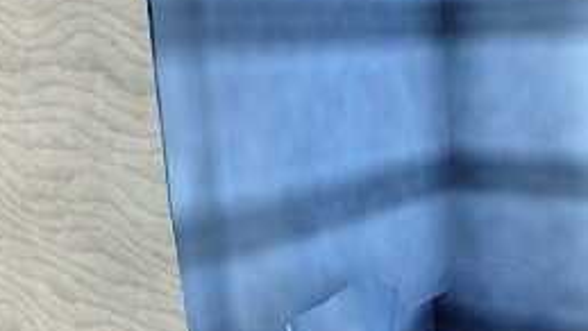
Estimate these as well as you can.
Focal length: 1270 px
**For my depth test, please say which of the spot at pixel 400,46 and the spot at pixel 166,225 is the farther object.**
The spot at pixel 166,225

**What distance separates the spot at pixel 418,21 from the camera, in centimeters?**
About 20.6 cm

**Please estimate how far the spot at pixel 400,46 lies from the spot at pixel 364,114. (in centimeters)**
About 1.8 cm

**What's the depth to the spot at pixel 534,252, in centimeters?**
About 20.3 cm

